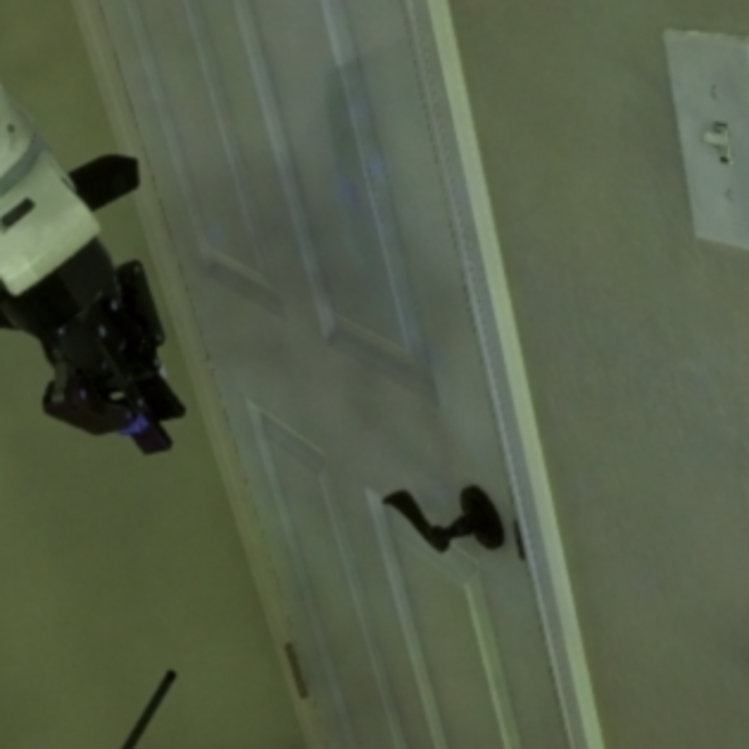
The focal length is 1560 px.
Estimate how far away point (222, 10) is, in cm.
151.6
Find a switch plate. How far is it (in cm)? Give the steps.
Location: (721, 98)
Opposite edges: (711, 33), (740, 247)
Size in the image = sqrt((740 - 711)^2 + (247 - 33)^2) = 216 px
Actual size: about 12.4 cm
Distance from the camera = focal length * actual size / size in the image = 1560 * 12.4 / 216 = 89.6 cm
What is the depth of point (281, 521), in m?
2.09
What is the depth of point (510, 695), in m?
1.56
